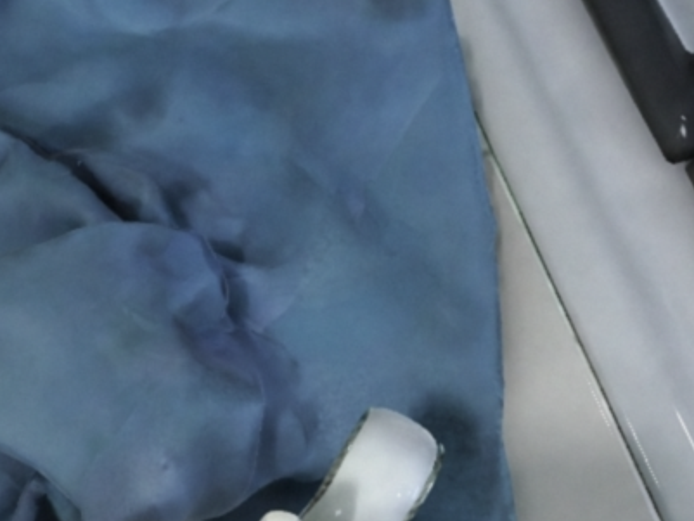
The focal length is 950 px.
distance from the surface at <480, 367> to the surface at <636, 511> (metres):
0.052
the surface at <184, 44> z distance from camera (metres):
0.231
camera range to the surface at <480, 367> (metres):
0.244
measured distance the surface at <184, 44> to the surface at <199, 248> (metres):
0.051
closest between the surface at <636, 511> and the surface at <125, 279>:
surface at <125, 279>
